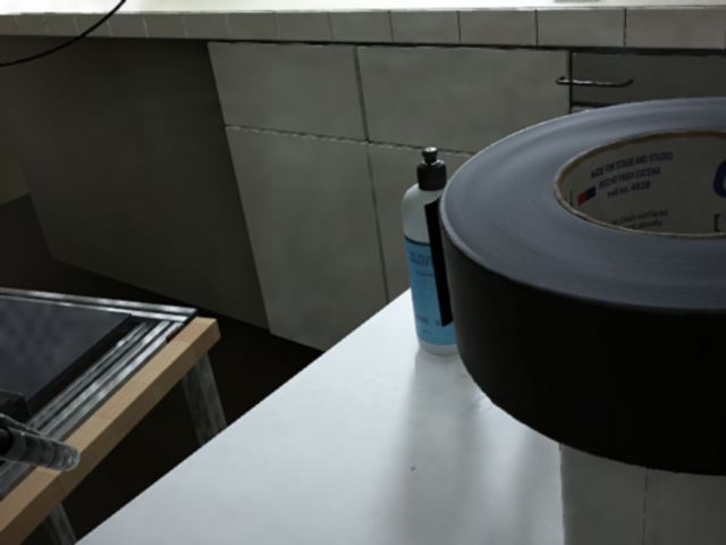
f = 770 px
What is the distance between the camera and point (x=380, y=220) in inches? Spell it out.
Sixty-eight inches
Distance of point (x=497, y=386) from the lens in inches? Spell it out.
Nine inches
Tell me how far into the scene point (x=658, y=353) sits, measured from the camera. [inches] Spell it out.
Seven inches
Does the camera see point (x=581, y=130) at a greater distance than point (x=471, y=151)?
Nope
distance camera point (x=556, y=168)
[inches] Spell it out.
Ten inches
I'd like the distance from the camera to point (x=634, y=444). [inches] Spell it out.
Eight inches
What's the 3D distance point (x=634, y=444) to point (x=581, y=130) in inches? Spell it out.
Five inches
